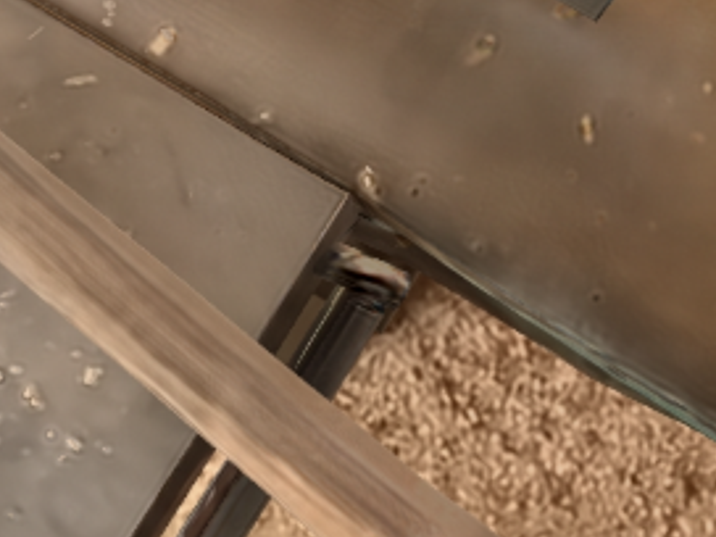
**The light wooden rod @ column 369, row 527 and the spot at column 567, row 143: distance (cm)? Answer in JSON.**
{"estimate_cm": 18.3}

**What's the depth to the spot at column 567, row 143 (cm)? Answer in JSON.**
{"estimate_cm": 53.5}

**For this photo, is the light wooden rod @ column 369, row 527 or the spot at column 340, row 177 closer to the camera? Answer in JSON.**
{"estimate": "light wooden rod @ column 369, row 527"}

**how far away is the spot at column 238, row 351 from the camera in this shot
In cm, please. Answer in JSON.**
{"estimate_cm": 47.5}

